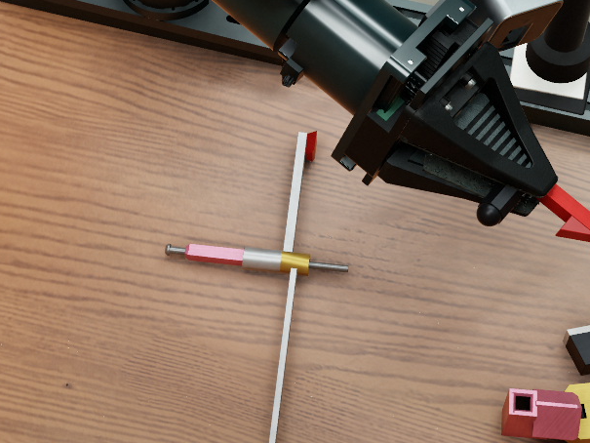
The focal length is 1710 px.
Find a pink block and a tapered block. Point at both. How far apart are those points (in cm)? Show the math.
Pink block: pixel (522, 411), depth ≈ 97.3 cm
Tapered block: pixel (584, 344), depth ≈ 100.9 cm
Difference in the image plane ≈ 5.6 cm
Depth difference = 100.9 - 97.3 = 3.6 cm
Total distance = √(difference in the image plane² + depth difference²) = √(5.6² + 3.6²) = 6.7 cm
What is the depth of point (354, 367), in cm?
103.1
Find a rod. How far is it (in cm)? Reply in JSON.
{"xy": [286, 258], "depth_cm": 105.4}
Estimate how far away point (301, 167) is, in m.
1.08
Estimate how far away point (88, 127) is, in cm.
112.6
